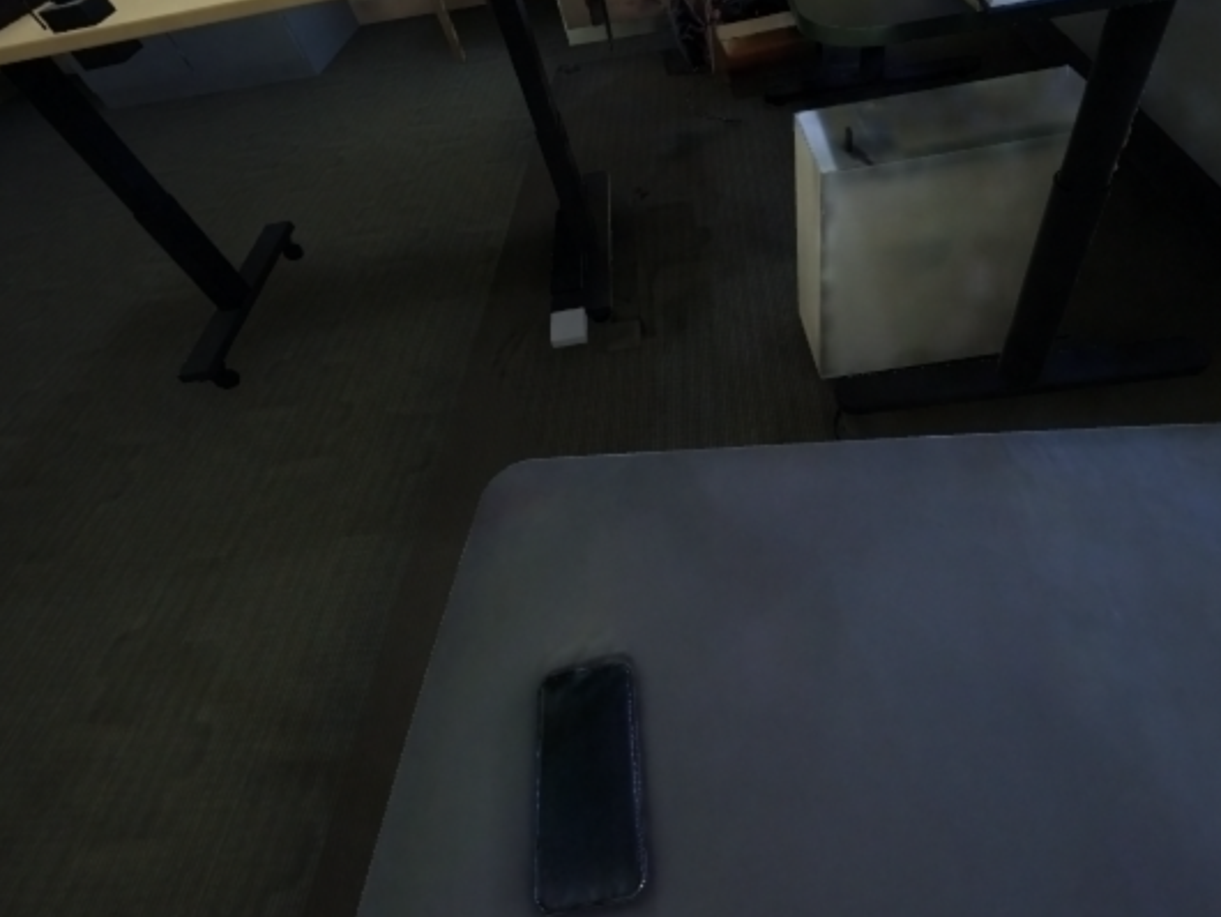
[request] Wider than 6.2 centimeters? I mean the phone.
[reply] yes
